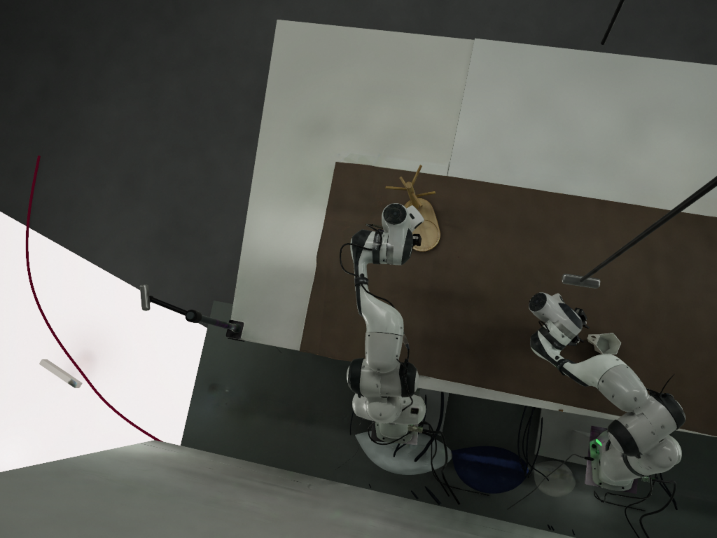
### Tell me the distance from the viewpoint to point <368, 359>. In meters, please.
1.86 metres

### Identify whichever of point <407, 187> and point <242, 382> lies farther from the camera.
point <242, 382>

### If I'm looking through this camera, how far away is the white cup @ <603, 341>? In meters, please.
2.39 metres

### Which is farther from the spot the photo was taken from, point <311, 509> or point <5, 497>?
point <311, 509>

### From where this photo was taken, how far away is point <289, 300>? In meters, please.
2.59 metres

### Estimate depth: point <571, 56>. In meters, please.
2.59 metres

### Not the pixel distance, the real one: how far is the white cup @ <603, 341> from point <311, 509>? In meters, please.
1.30 metres

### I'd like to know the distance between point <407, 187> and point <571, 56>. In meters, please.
0.94 metres

